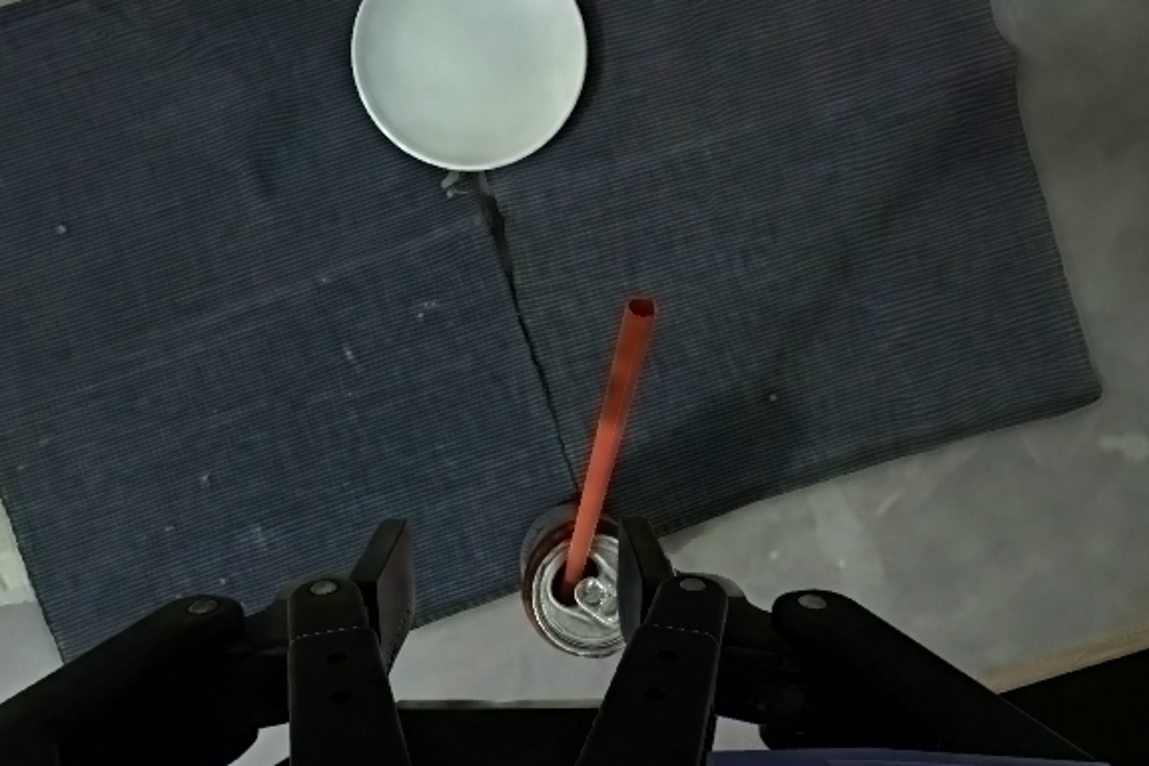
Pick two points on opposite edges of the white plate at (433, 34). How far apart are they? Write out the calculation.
Actual size ≈ 13.8 cm
Edges: (351, 51), (586, 51)
Size in pixels = 586 − 351 = 235 px
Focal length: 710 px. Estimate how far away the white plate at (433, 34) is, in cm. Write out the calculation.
Distance = focal length × actual size ÷ size in pixels = 710 × 13.8 ÷ 235 = 41.7 cm
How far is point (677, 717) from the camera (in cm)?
7.9
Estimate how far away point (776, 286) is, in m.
0.44
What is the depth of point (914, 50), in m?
0.43
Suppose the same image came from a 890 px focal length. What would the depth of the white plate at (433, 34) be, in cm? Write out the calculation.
Distance = focal length × actual size ÷ size in pixels = 890 × 13.8 ÷ 235 = 52.3 cm
